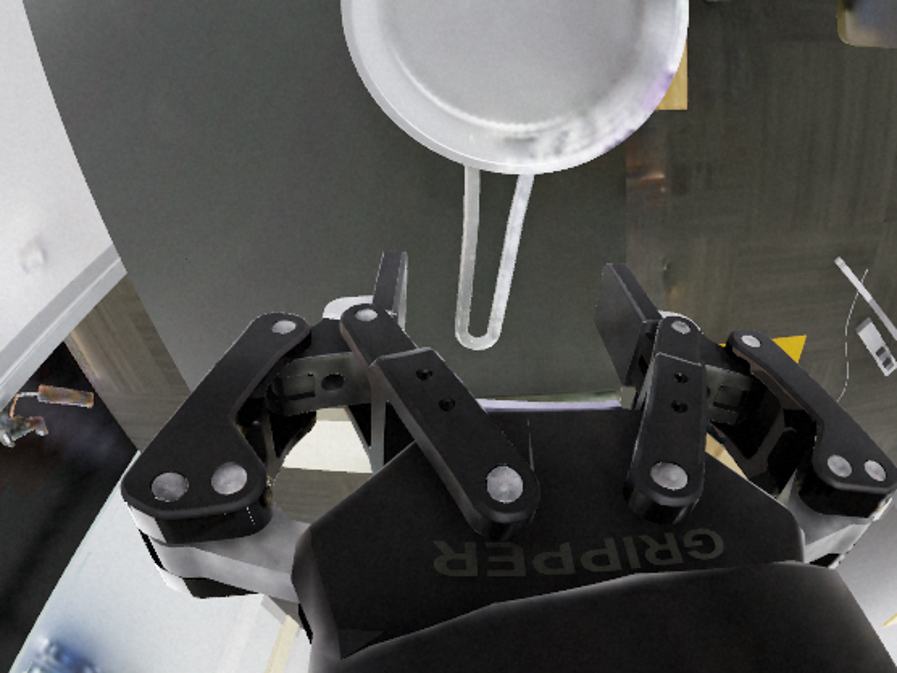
In the image from the wrist camera, what shift lines the gripper up on the spot at column 476, row 165?
1: left: 0.01 m; down: 0.03 m 2: left: 0.01 m; up: 0.03 m
2

What two moves in the plane normal to the approach direction would put the TCP in line with the spot at column 607, row 0?
1: left: 0.04 m; up: 0.09 m 2: right: 0.04 m; up: 0.09 m 3: left: 0.04 m; down: 0.09 m 4: right: 0.04 m; down: 0.09 m
2

How far is the spot at column 607, row 0 in front of your fingers, counting only the gripper's forward direction?
1: 0.08 m 2: 0.05 m
2

